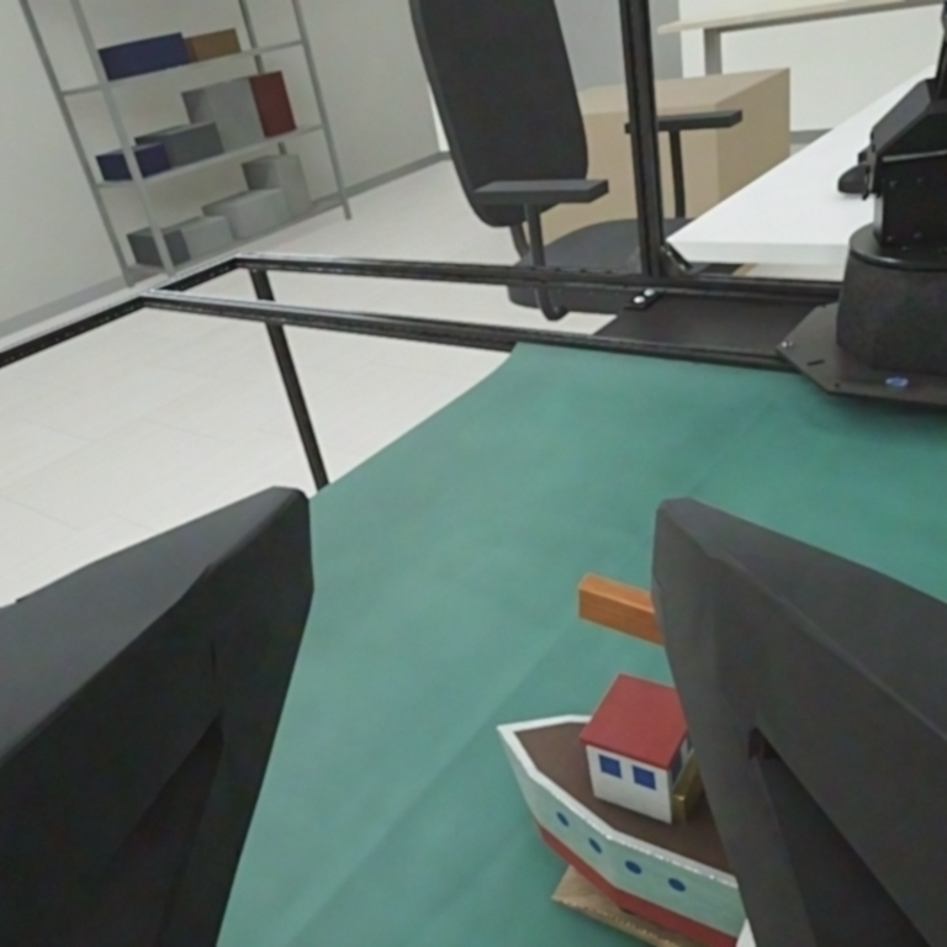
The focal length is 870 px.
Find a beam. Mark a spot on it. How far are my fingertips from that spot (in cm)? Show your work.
Where the fingertips would meet: at (482, 574), depth ≈ 8.9 cm
Beam: at (597, 601), depth ≈ 27.6 cm
Forward = object depth - fingertip depth = 27.6 - 8.9 = 18.7 cm
Right of the fingertips ≈ 3.8 cm
Down from the fingertips ≈ 3.0 cm
Total distance = √(forward² + right² + down²) = √(18.7² + 3.8² + 3.0²) = 19.3 cm
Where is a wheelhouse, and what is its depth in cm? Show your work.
Position in the image: (645, 731)
Opposite edges: (619, 805), (653, 681)
Size in the image = √((653 - 619)² + (805 - 681)²) = 129 px
True size ≈ 4.3 cm
Depth = focal length · true size / size in the image = 870 · 4.3 / 129 = 29.0 cm
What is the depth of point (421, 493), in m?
0.615
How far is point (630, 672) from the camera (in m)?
0.425
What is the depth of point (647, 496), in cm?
56.0
